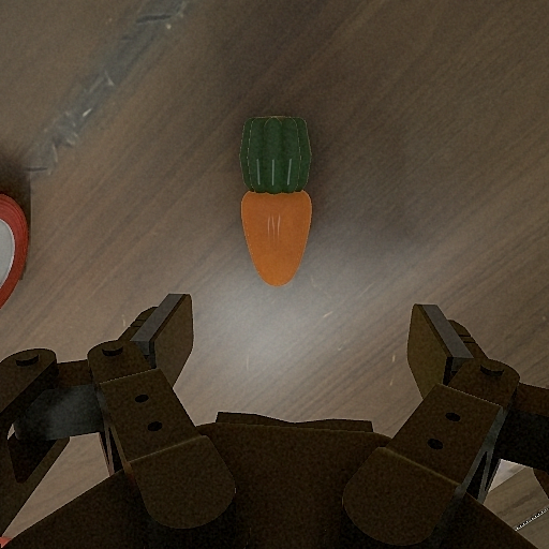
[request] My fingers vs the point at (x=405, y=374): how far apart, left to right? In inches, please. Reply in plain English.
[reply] For the fingers to line up with the point at (x=405, y=374), the hand should shift 2.7 in to the right.
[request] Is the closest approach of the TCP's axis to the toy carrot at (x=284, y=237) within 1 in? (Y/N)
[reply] Y
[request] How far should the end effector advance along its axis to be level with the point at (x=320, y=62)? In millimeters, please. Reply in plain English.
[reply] Depth-wise, along the approach, the point at (x=320, y=62) lies in front of the fingers by 124 mm.
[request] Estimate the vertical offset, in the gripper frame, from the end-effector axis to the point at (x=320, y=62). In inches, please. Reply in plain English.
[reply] The gripper's vertical error to the point at (x=320, y=62), expressed in its own frame, is 3.8 in up.
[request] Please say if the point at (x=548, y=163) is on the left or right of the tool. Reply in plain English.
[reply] To line up with the point at (x=548, y=163), the gripper must shift right.
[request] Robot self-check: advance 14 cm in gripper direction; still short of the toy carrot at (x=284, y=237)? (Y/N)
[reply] N
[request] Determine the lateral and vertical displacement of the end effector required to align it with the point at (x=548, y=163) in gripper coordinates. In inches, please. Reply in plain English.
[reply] Aligning the claw with the point at (x=548, y=163) in the gripper frame takes 5.3 in to the right and 1.7 in up.
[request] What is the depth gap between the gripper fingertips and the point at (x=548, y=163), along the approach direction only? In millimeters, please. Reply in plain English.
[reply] Only counting the approach direction, the point at (x=548, y=163) is forward of the fingertip plane by 121 mm.
